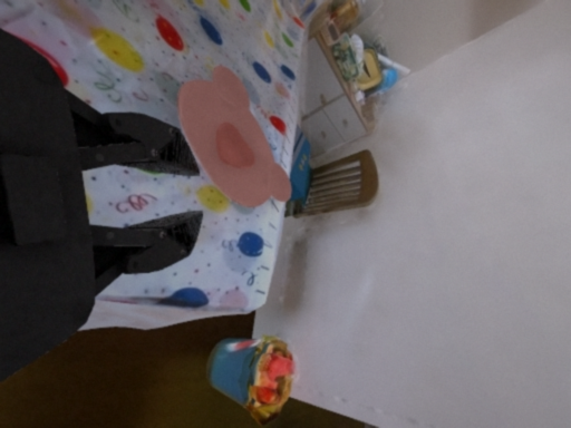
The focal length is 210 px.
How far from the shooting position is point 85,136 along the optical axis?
0.09 m

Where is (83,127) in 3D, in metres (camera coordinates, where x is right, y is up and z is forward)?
(-0.084, 0.036, 0.088)

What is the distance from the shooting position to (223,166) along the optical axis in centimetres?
32.0

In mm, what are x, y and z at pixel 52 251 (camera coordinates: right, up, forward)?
(-62, -10, 57)

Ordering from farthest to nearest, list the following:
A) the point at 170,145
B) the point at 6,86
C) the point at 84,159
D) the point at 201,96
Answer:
the point at 201,96
the point at 170,145
the point at 84,159
the point at 6,86

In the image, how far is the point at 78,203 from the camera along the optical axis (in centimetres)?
6.4

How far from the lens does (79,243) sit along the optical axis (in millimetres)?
64

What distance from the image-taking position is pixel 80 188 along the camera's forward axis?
65 millimetres

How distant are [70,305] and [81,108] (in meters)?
0.07

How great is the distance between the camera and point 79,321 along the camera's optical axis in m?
0.06

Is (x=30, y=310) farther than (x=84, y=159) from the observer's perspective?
No

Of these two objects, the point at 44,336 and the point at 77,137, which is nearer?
the point at 44,336

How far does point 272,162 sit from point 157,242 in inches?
11.29

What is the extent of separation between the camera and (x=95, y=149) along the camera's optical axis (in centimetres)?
8.4

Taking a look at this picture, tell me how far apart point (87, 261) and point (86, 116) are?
2.37 inches

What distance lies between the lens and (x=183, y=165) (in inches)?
5.86

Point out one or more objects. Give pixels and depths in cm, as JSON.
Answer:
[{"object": "heart-shaped dish", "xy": [229, 143], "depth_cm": 33.7}, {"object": "pink plate", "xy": [262, 182], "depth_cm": 37.3}]

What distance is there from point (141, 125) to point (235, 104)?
0.938 feet
